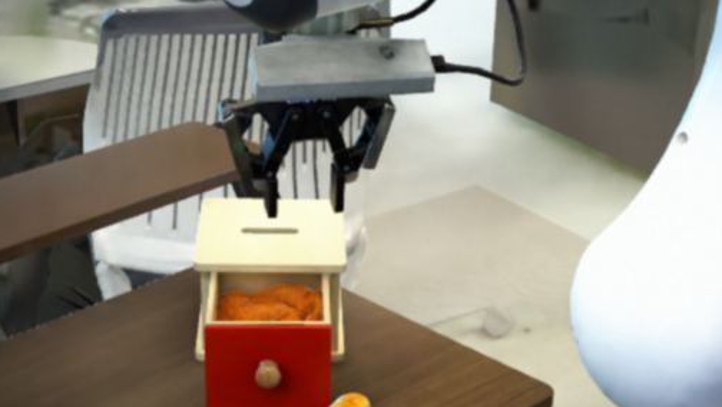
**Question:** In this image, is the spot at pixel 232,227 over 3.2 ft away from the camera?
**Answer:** yep

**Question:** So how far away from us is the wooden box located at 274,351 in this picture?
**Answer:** approximately 4.5 ft

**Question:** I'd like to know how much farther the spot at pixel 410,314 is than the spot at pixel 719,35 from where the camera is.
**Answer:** approximately 7.7 ft

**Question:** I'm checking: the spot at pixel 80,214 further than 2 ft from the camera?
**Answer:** yep

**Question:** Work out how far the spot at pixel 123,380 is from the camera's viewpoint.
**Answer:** approximately 4.7 ft

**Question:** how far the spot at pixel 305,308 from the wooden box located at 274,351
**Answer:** approximately 0.3 ft

